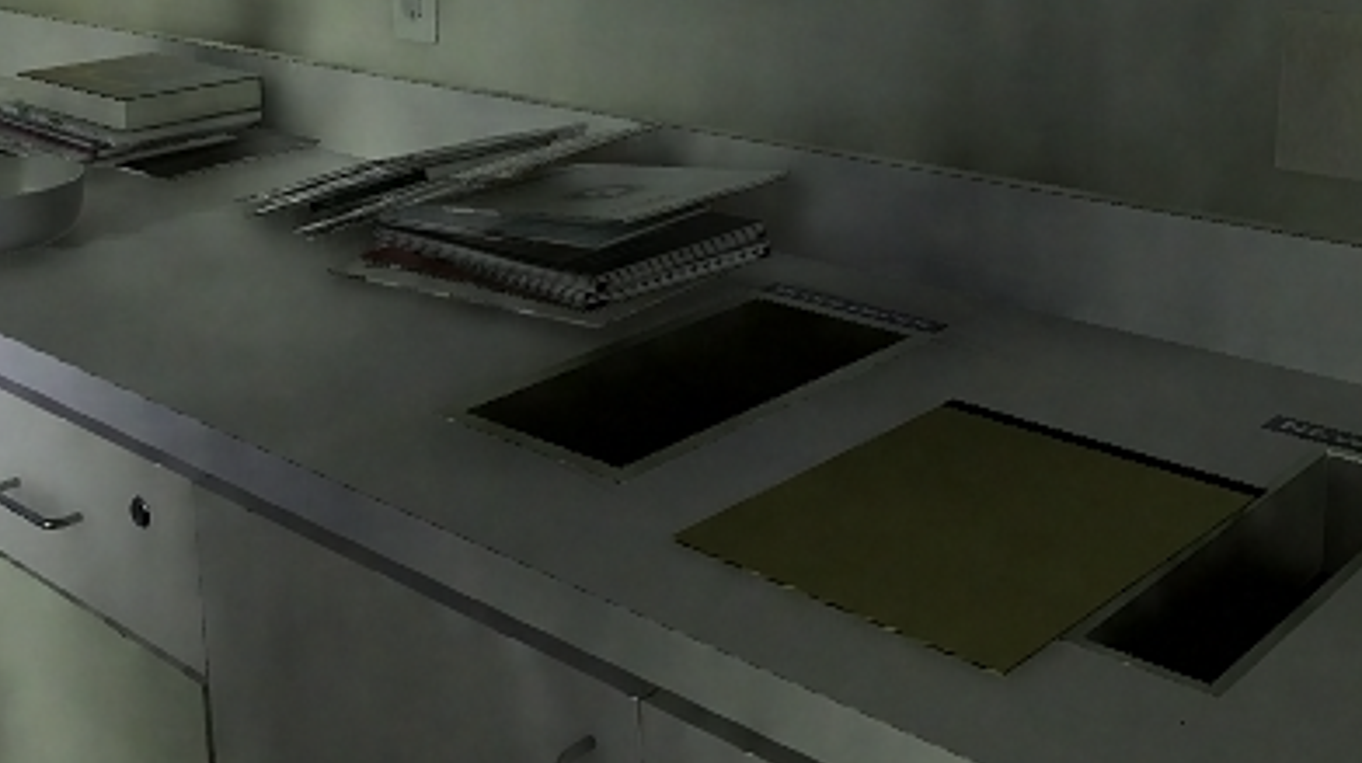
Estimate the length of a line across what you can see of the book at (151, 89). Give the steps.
Real span ~ 27.3 cm
Opposite edges: (35, 107), (260, 73)
Span in pixels = sqrt((260 - 35)**2 + (107 - 73)**2) = 228 px
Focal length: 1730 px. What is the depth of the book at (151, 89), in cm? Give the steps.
Distance from the camera = focal length * real span / span in pixels = 1730 * 27.3 / 228 = 207.1 cm
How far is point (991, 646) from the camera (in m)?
0.886
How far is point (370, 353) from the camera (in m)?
1.351
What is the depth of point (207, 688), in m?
1.282
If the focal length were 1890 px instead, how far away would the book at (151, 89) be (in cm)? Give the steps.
Distance from the camera = focal length * real span / span in pixels = 1890 * 27.3 / 228 = 226.3 cm
